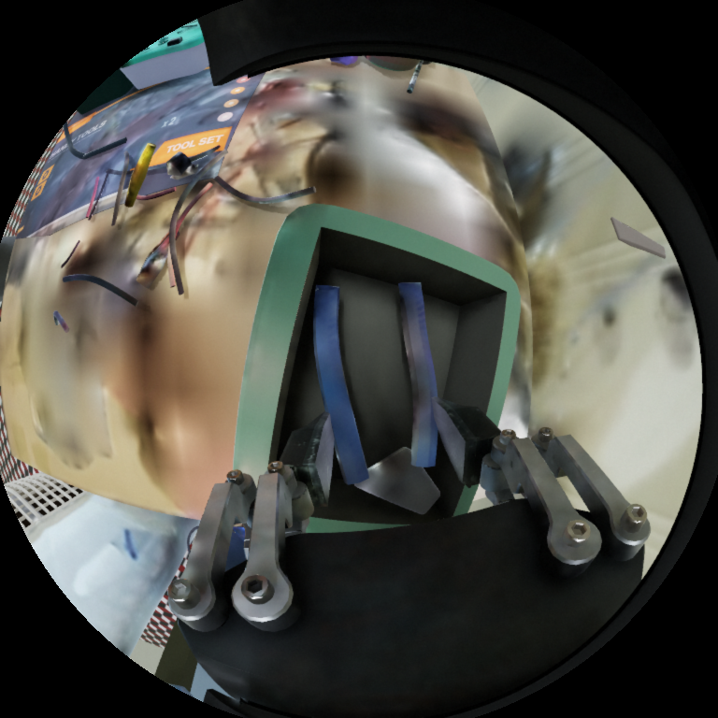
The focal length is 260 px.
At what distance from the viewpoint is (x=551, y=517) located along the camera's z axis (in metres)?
0.032

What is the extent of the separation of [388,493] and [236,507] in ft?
0.298

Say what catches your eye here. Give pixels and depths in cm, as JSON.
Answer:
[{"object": "blue handled pliers", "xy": [391, 484], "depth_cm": 12.5}]

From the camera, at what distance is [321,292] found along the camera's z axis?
0.144 m

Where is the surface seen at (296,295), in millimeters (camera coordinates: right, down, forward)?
(-27, -27, 107)

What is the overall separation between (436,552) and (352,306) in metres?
0.147

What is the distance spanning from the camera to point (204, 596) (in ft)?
0.078

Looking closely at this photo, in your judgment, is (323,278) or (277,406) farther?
(323,278)

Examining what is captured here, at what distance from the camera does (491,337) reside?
0.447 ft

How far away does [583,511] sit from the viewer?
34mm

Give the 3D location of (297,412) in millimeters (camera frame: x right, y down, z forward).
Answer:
(-39, 34, 161)

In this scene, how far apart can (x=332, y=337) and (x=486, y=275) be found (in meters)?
0.091

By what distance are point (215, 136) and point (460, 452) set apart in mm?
292

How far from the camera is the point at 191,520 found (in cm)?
46.1

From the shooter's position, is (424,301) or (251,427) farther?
(424,301)

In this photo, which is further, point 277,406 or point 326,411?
point 326,411

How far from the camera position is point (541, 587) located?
2.3 centimetres

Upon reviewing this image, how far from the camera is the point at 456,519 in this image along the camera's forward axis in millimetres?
46
